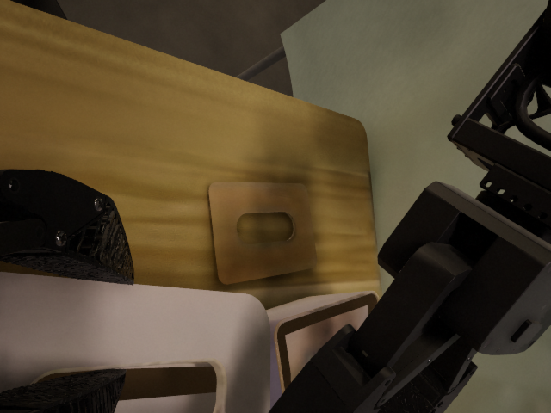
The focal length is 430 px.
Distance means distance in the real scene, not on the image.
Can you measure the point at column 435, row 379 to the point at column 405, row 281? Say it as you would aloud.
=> ninety-seven millimetres
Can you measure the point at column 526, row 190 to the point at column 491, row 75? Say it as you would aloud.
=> three hundred eighty-six millimetres
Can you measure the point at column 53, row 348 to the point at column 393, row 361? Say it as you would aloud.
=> one hundred thirty-one millimetres
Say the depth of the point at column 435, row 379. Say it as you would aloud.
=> two hundred twenty-eight millimetres
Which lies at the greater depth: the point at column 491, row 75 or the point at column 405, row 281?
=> the point at column 491, row 75
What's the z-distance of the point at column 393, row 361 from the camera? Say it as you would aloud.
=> one hundred sixty-five millimetres
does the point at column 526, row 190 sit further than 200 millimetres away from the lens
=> no
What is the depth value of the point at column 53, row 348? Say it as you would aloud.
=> one hundred sixty-four millimetres
